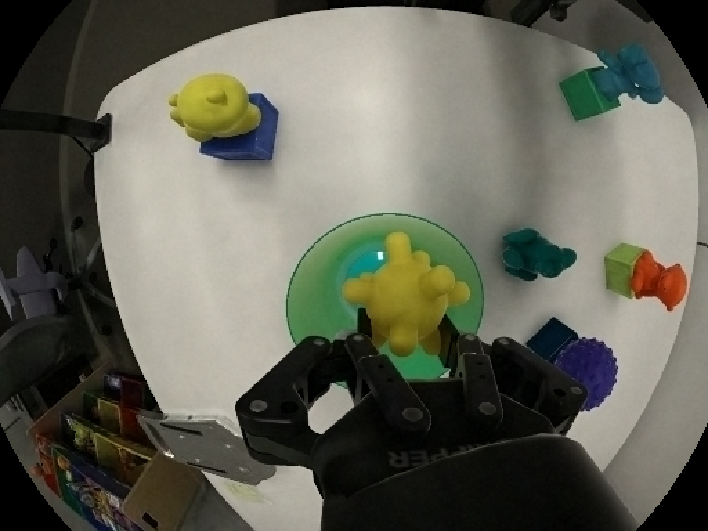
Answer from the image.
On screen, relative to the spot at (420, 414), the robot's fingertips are higher.
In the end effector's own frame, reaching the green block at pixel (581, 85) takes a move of 23cm to the right, 24cm up and 7cm forward.
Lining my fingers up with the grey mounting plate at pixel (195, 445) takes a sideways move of 30cm to the left.
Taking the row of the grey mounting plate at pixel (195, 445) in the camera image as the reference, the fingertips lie above it.
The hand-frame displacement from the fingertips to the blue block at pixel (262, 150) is 11cm to the left, 12cm up and 7cm forward.
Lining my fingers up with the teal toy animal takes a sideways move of 15cm to the right.
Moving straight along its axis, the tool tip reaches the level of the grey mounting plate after 8cm.
